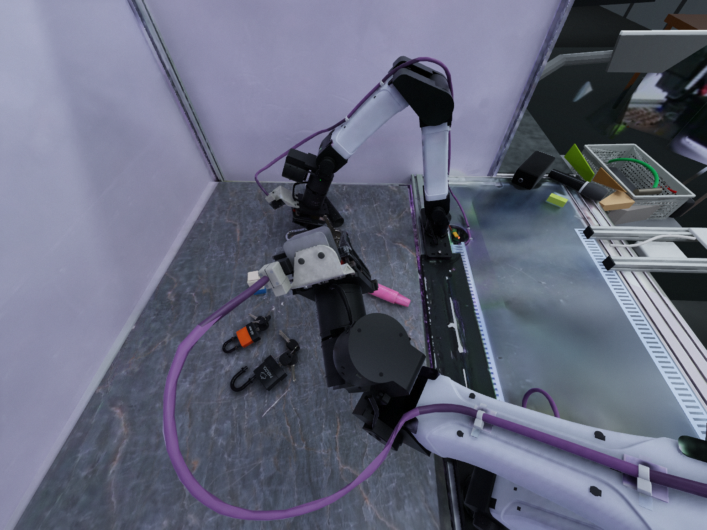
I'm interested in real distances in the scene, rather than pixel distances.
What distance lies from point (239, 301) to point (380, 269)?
59.0 cm

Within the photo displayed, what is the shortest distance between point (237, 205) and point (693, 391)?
1238 millimetres

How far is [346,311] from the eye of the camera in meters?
0.30

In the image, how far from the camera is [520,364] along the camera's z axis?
61.0 centimetres

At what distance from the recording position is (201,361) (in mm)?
629

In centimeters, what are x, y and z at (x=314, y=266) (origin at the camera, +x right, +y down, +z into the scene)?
(-3.6, 0.2, 25.5)

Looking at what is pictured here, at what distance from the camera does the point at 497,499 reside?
338 mm

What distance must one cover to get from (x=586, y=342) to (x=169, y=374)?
2.623ft

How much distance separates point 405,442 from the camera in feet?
0.97

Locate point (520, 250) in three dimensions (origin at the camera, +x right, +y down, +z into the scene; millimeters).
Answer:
(478, -40, 804)

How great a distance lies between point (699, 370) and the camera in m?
0.60

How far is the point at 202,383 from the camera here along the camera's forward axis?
0.60 m

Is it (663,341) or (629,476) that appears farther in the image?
(663,341)

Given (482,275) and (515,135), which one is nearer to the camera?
(482,275)

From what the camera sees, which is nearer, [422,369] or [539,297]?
[422,369]

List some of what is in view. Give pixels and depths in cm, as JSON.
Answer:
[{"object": "pink microphone", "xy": [388, 291], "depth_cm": 69.4}, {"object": "black padlock", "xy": [270, 371], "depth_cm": 58.6}]

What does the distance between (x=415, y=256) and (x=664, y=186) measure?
0.99m

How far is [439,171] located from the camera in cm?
65.1
